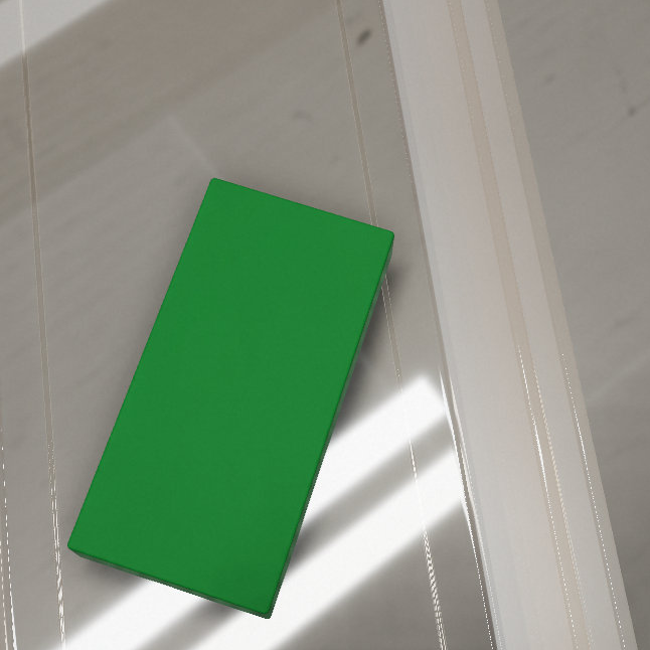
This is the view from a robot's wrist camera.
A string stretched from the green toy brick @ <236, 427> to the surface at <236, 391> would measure 6 millimeters.
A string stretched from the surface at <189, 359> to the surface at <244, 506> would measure 25 millimeters.
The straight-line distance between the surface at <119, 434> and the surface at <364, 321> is 42 millimeters.
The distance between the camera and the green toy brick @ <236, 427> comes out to 192 millimeters.
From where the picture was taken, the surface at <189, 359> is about 195 millimeters away.
